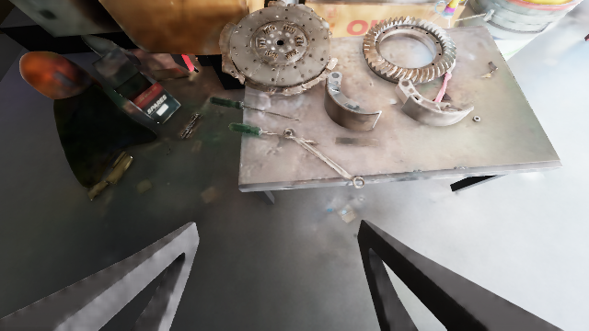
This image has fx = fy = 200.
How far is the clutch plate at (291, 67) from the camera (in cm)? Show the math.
Physical span: about 30.4 cm
Opposite edges: (230, 46), (331, 46)
Apparent span = 331 - 230 = 101 px
Depth = focal length * physical span / apparent span = 200 * 30.4 / 101 = 60.2 cm
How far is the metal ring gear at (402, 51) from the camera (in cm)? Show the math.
Physical span: about 27.8 cm
Opposite edges: (362, 51), (455, 51)
Apparent span = 455 - 362 = 93 px
Depth = focal length * physical span / apparent span = 200 * 27.8 / 93 = 59.8 cm
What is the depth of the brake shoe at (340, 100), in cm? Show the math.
Physical span: about 17.8 cm
Opposite edges: (324, 85), (371, 129)
Apparent span = sqrt((371 - 324)^2 + (129 - 85)^2) = 64 px
Depth = focal length * physical span / apparent span = 200 * 17.8 / 64 = 55.6 cm
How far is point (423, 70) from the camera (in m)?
0.593
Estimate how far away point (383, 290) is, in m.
0.089
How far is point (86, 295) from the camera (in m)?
0.053
